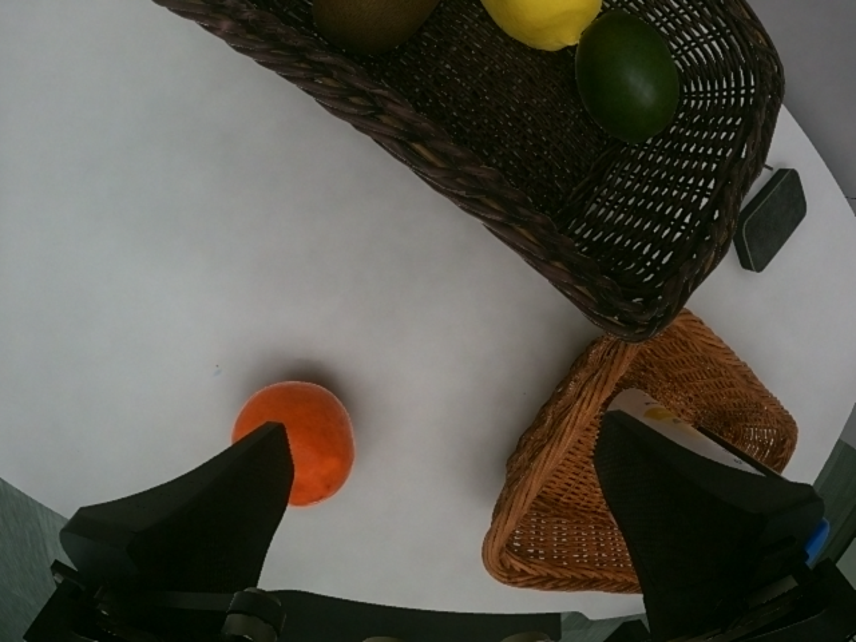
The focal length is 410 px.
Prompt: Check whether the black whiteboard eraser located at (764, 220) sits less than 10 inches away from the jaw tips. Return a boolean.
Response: false

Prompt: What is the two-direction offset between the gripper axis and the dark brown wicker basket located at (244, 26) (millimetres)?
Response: left: 64 millimetres / up: 133 millimetres

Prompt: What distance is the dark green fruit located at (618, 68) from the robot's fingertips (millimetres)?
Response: 185 millimetres

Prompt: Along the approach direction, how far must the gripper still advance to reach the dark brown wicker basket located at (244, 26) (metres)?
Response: 0.018 metres

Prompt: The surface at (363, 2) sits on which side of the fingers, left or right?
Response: left

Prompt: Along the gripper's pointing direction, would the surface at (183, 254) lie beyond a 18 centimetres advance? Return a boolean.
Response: false

